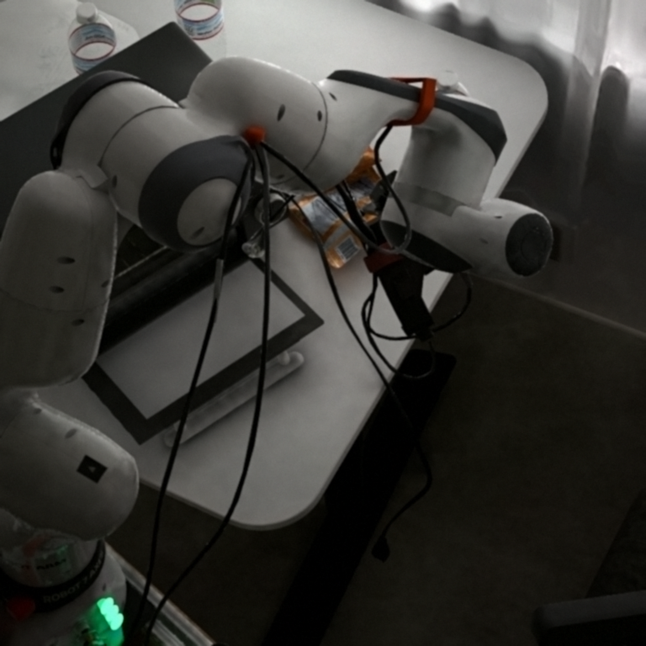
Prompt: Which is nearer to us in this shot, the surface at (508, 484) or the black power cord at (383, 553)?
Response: The black power cord at (383, 553).

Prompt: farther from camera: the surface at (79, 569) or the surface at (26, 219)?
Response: The surface at (79, 569).

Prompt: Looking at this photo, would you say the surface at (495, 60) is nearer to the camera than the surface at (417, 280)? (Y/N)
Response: N.

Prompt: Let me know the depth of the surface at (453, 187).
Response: About 2.05 meters.

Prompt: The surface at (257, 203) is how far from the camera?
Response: About 2.45 meters.

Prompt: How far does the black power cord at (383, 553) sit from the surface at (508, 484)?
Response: About 0.51 meters.

